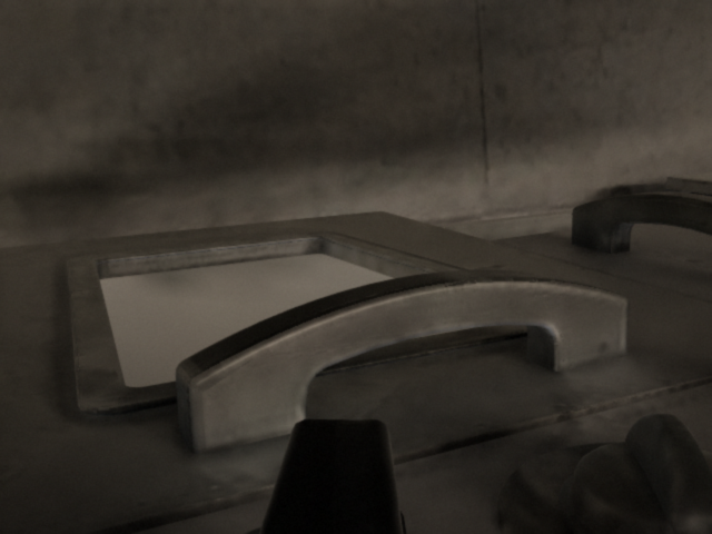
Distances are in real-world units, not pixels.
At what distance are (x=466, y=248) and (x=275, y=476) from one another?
22.9 centimetres

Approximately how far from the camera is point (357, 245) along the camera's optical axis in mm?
371

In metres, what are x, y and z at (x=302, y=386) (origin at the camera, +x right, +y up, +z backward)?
(-0.012, -0.026, -0.174)

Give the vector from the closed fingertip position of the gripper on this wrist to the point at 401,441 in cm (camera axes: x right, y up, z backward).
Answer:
(1.1, -0.9, -7.0)

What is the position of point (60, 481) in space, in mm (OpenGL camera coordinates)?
(-58, -42, -155)

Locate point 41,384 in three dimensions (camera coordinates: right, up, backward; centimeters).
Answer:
(-8.3, -3.1, -20.7)

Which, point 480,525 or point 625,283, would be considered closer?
point 480,525

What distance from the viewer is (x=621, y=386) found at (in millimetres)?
198

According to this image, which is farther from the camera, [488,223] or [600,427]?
[488,223]

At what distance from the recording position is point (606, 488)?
13.4 cm

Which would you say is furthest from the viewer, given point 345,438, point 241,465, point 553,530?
point 241,465

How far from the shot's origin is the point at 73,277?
318 millimetres

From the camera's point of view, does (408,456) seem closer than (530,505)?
No

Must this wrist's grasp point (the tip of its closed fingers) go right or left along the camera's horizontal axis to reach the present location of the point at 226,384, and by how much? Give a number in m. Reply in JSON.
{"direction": "left", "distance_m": 0.026}

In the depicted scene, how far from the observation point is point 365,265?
1.194ft

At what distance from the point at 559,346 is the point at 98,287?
7.05 inches

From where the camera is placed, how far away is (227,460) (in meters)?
0.163

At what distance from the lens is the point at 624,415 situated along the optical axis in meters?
0.184

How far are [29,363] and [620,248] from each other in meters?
0.251

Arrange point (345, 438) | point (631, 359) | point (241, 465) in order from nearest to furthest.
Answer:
point (345, 438) → point (241, 465) → point (631, 359)

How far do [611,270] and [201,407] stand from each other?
211 millimetres

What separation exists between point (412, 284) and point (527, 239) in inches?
8.47

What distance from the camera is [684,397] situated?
193 mm

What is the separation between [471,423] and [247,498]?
5.5cm

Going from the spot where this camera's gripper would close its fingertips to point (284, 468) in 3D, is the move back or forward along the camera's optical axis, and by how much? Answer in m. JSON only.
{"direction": "back", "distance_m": 0.018}

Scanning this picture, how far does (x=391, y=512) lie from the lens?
72mm

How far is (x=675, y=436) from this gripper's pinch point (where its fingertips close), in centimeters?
6.4
